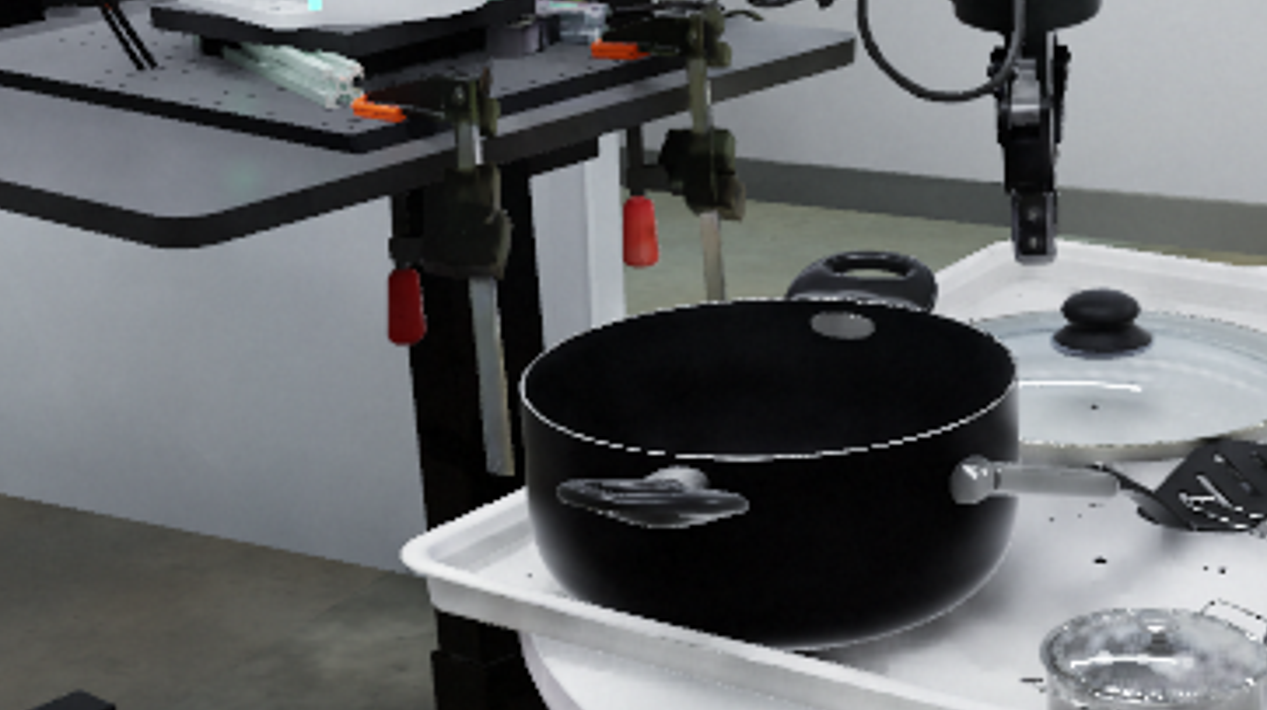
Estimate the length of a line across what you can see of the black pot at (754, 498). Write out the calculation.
True size ≈ 23.8 cm
Edge pixels: (535, 542), (1018, 397)
Size in the image = sqrt((1018 - 535)^2 + (542 - 397)^2) = 504 px
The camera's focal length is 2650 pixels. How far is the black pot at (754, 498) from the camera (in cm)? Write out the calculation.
Distance = focal length * true size / size in the image = 2650 * 23.8 / 504 = 125.1 cm
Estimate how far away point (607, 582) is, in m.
1.23
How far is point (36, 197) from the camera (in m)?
1.54
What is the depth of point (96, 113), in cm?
173.1
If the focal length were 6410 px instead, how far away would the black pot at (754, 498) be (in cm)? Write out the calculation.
Distance = focal length * true size / size in the image = 6410 * 23.8 / 504 = 302.7 cm
